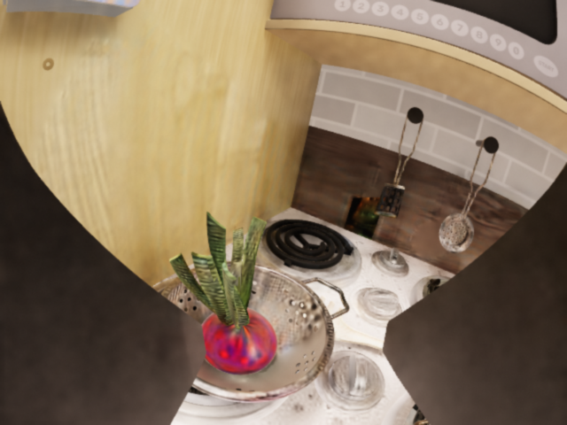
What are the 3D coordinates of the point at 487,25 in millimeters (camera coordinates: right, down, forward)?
(153, -140, 108)

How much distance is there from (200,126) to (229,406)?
0.20 m

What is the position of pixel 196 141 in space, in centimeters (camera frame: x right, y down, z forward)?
(-6.9, -5.7, 18.8)

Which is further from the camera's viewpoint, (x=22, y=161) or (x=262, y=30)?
(x=262, y=30)

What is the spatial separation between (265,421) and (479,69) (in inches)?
10.95

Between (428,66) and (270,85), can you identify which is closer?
(428,66)

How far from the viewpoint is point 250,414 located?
11.1 cm

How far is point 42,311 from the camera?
0.02 meters

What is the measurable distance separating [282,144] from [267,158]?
3.4 centimetres

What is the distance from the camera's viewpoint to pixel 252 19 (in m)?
0.17

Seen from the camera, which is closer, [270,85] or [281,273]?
[281,273]

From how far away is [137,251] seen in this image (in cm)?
17.2

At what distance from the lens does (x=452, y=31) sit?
12.5 centimetres

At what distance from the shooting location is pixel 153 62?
0.12 metres

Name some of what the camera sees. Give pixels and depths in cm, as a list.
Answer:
- metal strainer (469, 225): 24.3 cm
- metal slotted spatula (383, 213): 29.3 cm
- metal colander (268, 384): 11.1 cm
- stove knob (383, 298): 22.0 cm

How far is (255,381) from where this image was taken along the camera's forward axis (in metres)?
0.12

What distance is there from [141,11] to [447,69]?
0.23 m

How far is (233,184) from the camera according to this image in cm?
25.2
